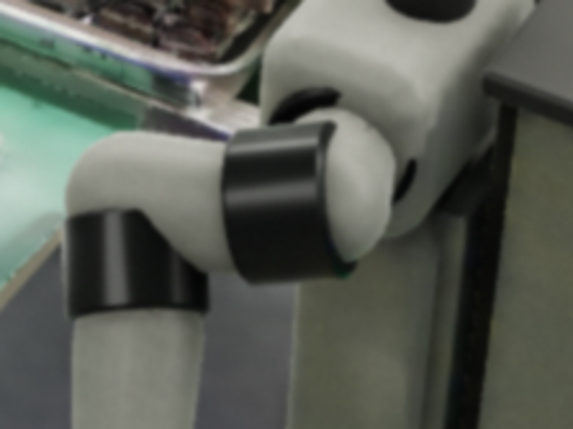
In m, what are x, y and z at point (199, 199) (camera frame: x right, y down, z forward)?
(-0.052, -0.009, 2.006)

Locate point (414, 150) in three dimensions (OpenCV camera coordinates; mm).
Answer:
(78, -39, 2056)

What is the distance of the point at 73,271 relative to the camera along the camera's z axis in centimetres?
202.9

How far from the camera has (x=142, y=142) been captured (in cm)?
203.6

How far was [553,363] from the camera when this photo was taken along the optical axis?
84.97 inches

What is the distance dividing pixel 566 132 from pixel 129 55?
0.737 meters

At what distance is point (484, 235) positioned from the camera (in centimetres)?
213.4

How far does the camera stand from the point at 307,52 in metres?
2.051

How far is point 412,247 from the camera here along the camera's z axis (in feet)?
6.952

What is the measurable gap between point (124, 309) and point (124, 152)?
96 millimetres

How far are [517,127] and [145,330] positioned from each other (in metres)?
0.260

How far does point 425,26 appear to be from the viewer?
2.068 metres

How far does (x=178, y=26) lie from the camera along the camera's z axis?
108.22 inches

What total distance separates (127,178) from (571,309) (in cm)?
30.4

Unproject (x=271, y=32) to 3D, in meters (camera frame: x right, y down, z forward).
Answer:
(-0.012, -0.146, 2.712)

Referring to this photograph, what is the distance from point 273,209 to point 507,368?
26.7 cm

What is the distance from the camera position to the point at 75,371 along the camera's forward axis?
2.032m

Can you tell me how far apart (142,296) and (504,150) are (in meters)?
0.249
